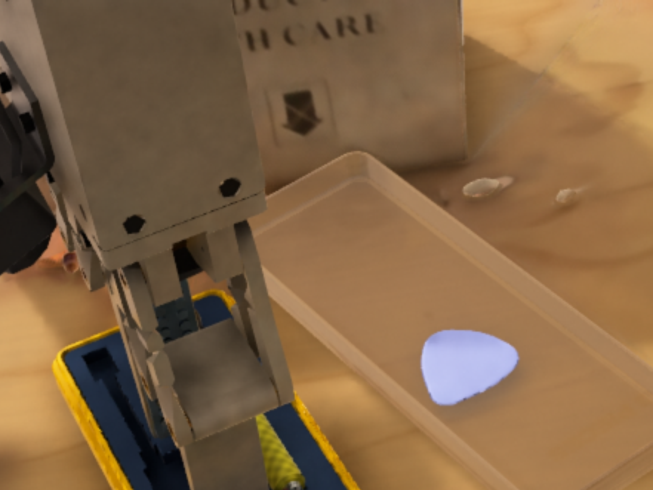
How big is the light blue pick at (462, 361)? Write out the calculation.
Physical size ≈ 2.9 cm
Endpoints: (423, 376), (509, 344)
Size in pixels = √((509 - 423)² + (376 - 344)²) = 92 px
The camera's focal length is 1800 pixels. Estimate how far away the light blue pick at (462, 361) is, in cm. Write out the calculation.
Depth = focal length × physical size / size in pixels = 1800 × 2.9 / 92 = 56.7 cm
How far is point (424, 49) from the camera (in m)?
0.59
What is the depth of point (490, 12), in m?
0.69
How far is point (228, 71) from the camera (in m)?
0.38
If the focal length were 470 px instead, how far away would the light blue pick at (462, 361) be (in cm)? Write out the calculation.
Depth = focal length × physical size / size in pixels = 470 × 2.9 / 92 = 14.8 cm
